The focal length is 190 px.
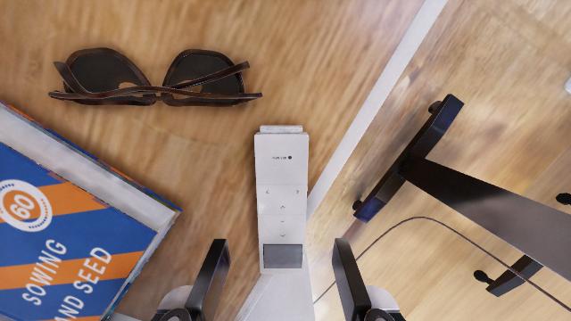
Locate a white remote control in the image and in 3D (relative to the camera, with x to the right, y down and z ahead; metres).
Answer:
(287, 227), at (0.002, 0.057, 0.165)

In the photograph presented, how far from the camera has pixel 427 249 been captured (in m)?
1.073

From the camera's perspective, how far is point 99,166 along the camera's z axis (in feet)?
0.514

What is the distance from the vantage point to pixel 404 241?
1059 mm

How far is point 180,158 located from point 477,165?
128.1cm

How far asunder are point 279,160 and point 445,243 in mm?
1352

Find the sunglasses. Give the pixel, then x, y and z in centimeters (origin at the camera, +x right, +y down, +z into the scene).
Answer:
(86, 87), at (-15.1, -5.5, 14.6)

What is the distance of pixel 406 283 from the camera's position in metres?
1.140

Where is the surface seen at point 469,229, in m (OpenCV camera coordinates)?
(0.987, 0.370, 1.038)

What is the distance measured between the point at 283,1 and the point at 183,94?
0.304 ft

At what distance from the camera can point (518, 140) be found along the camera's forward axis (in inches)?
35.61

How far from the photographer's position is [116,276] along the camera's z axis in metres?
0.147

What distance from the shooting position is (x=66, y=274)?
147mm

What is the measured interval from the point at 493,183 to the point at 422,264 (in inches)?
22.05

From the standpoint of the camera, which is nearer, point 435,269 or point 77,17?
point 77,17

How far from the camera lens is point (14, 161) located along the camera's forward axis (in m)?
0.123

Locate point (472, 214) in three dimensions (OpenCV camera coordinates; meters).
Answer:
(0.464, 0.134, 0.481)

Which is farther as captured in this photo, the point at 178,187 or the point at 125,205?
the point at 178,187

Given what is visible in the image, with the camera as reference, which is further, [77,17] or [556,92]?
[556,92]
